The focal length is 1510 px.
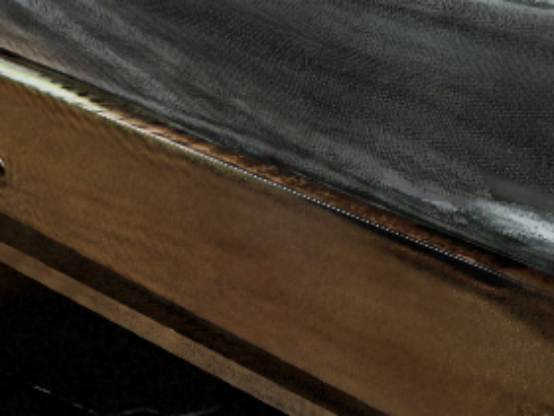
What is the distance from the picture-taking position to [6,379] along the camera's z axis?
1.30 meters

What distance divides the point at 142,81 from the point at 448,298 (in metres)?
0.28

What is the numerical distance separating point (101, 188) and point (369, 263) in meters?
0.26

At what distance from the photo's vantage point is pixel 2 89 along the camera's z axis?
104.9 centimetres

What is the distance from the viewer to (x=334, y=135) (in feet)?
2.58

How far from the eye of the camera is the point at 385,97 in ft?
2.42

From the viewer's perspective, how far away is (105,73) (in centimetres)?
97.6

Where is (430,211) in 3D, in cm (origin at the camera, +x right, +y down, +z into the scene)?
(7.6, 0.2, 74.4)

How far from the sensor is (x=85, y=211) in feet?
3.29

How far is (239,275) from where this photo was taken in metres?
0.88

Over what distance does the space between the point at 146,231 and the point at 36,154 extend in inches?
5.05

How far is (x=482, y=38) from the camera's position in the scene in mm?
661

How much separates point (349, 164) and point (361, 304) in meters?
0.07

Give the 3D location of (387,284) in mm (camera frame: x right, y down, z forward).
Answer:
(57, 40, 778)
